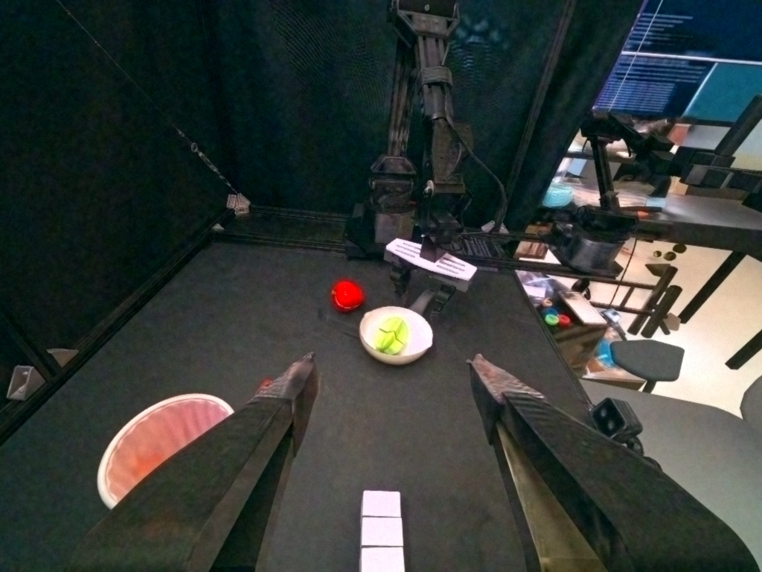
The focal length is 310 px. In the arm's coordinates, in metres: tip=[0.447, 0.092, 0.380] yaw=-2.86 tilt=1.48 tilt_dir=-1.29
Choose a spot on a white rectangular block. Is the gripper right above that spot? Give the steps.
White rectangular block: pixel (378, 503)
Where the gripper would land: (357, 564)
Offset right in the image ≈ 0.016 m
Offset up in the image ≈ 0.037 m
Image right, in the arm's axes = (cos(yaw), sin(yaw)) = (cos(-2.86), sin(-2.86)) = (-0.961, -0.278)
Image up, in the arm's axes = (-sin(yaw), cos(yaw)) = (0.278, -0.961)
Move = offset right × image right + offset up × image up = 0.016 × (-0.961, -0.278) + 0.037 × (0.278, -0.961) = (-0.005, -0.040) m
Goal = tip + move = (0.447, 0.092) + (-0.005, -0.040) = (0.442, 0.052) m
Length of the move = √((-0.005)² + (-0.040)²) = 0.040 m
Lined up (within 0.02 m)? 0.040 ≥ 0.02, so no
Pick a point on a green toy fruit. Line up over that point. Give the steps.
Green toy fruit: pixel (397, 323)
Where the gripper would land: (357, 564)
Offset right in the image ≈ 0.044 m
Offset up in the image ≈ 0.291 m
Image right, in the arm's axes = (cos(yaw), sin(yaw)) = (cos(-2.86), sin(-2.86)) = (-0.961, -0.278)
Image up, in the arm's axes = (-sin(yaw), cos(yaw)) = (0.278, -0.961)
Move = offset right × image right + offset up × image up = 0.044 × (-0.961, -0.278) + 0.291 × (0.278, -0.961) = (0.039, -0.292) m
Goal = tip + move = (0.447, 0.092) + (0.039, -0.292) = (0.486, -0.200) m
Length of the move = √(0.039² + (-0.292)²) = 0.295 m
Lined up already (within 0.02 m)? 0.295 ≥ 0.02, so no
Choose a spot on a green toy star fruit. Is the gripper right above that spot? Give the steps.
Green toy star fruit: pixel (386, 342)
Where the gripper would land: (357, 564)
Offset right in the image ≈ 0.026 m
Offset up in the image ≈ 0.252 m
Image right, in the arm's axes = (cos(yaw), sin(yaw)) = (cos(-2.86), sin(-2.86)) = (-0.961, -0.278)
Image up, in the arm's axes = (-sin(yaw), cos(yaw)) = (0.278, -0.961)
Move = offset right × image right + offset up × image up = 0.026 × (-0.961, -0.278) + 0.252 × (0.278, -0.961) = (0.045, -0.249) m
Goal = tip + move = (0.447, 0.092) + (0.045, -0.249) = (0.492, -0.157) m
Length of the move = √(0.045² + (-0.249)²) = 0.253 m
Lined up (within 0.02 m)? 0.253 ≥ 0.02, so no
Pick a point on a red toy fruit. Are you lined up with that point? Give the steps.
Red toy fruit: pixel (342, 293)
Where the gripper would land: (357, 564)
Offset right in the image ≈ -0.052 m
Offset up in the image ≈ 0.356 m
Image right, in the arm's axes = (cos(yaw), sin(yaw)) = (cos(-2.86), sin(-2.86)) = (-0.961, -0.278)
Image up, in the arm's axes = (-sin(yaw), cos(yaw)) = (0.278, -0.961)
Move = offset right × image right + offset up × image up = -0.052 × (-0.961, -0.278) + 0.356 × (0.278, -0.961) = (0.149, -0.328) m
Goal = tip + move = (0.447, 0.092) + (0.149, -0.328) = (0.596, -0.236) m
Length of the move = √(0.149² + (-0.328)²) = 0.360 m
Lined up (within 0.02 m)? 0.360 ≥ 0.02, so no
